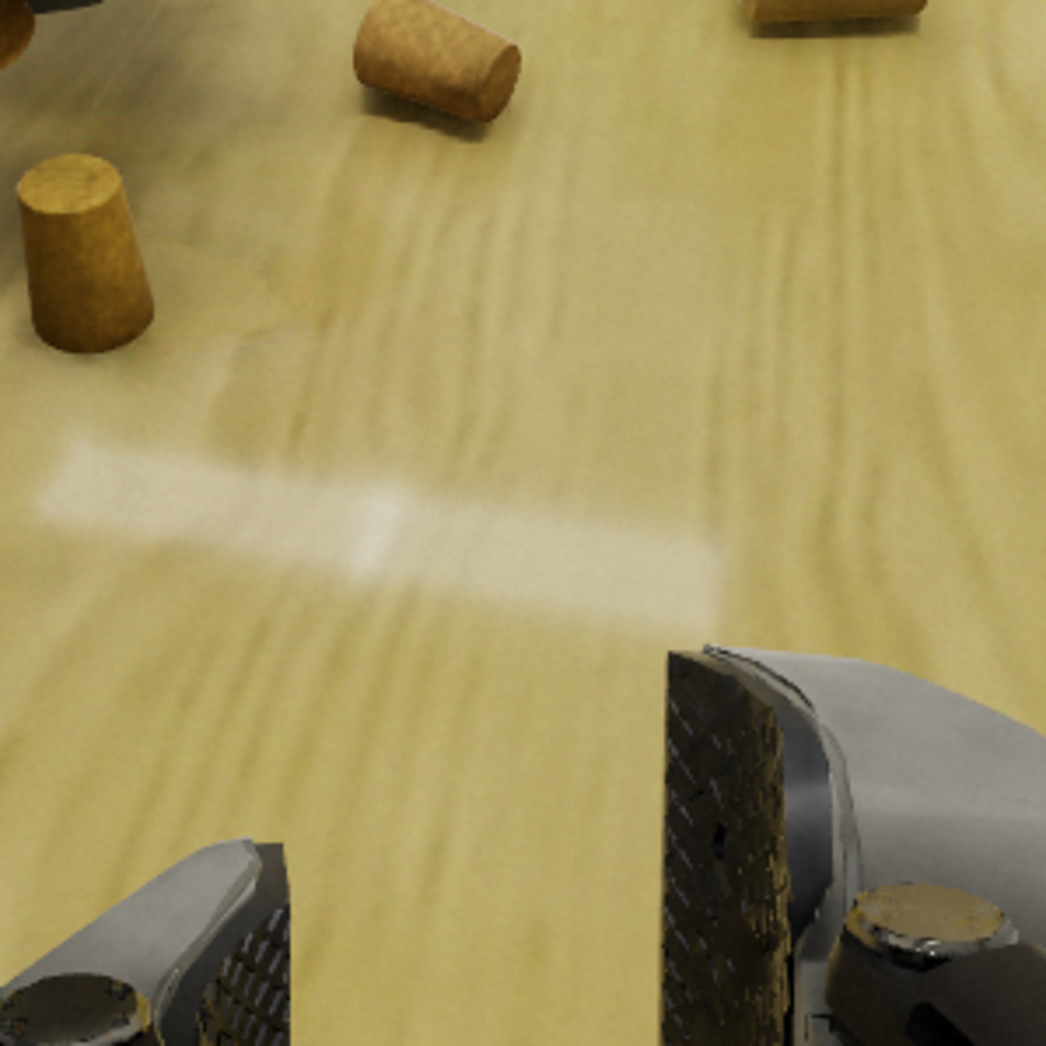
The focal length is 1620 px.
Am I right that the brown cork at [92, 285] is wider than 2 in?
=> Nope
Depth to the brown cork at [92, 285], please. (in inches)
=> 11.2
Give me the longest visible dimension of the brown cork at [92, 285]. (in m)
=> 0.036
